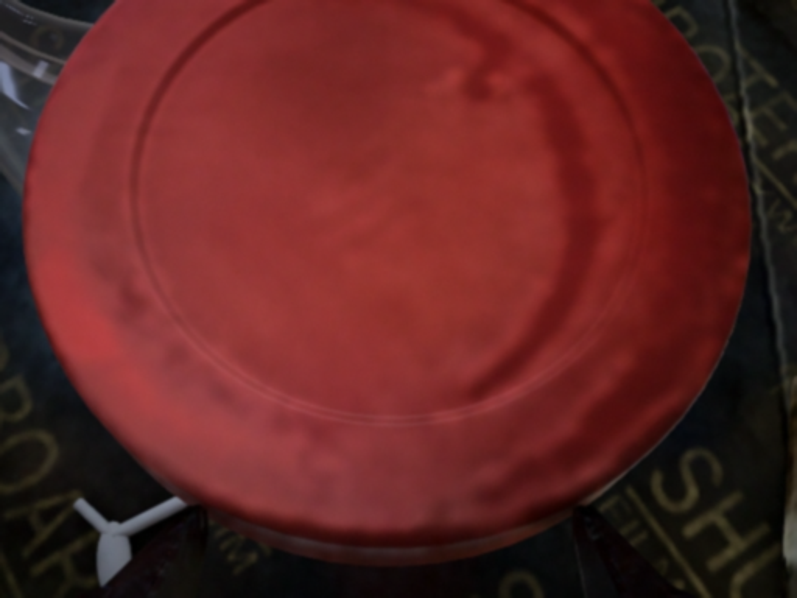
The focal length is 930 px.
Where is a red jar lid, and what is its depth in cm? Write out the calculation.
Position in the image: (251, 270)
Opposite edges: (29, 283), (745, 283)
Size in pixels = 745 - 29 = 716 px
Actual size ≈ 11.8 cm
Depth = focal length * actual size / size in pixels = 930 * 11.8 / 716 = 15.3 cm
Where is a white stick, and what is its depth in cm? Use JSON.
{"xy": [115, 553], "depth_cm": 37.5}
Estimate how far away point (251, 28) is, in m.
0.174
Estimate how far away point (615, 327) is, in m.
0.153
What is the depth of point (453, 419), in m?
0.146
